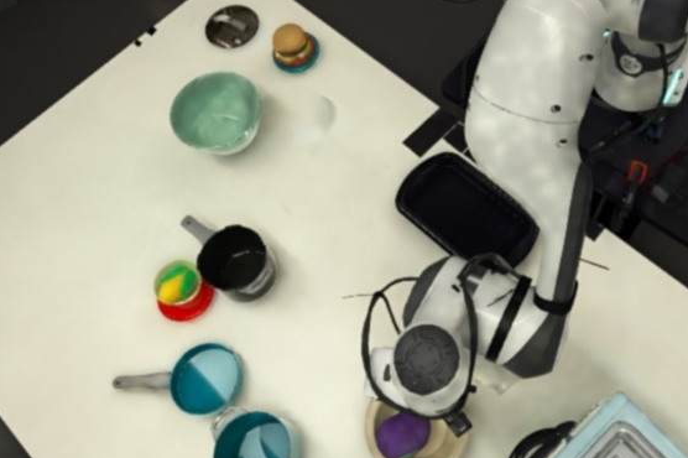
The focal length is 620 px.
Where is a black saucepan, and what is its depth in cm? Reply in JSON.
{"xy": [238, 267], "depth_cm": 110.2}
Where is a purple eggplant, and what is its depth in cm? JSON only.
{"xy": [397, 446], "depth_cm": 90.0}
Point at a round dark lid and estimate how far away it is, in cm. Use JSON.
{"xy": [232, 34], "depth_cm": 130.3}
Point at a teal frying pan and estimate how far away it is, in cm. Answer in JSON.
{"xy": [218, 376], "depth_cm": 102.6}
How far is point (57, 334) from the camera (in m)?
1.074
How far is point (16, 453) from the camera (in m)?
1.330
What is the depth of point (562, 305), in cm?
64.7
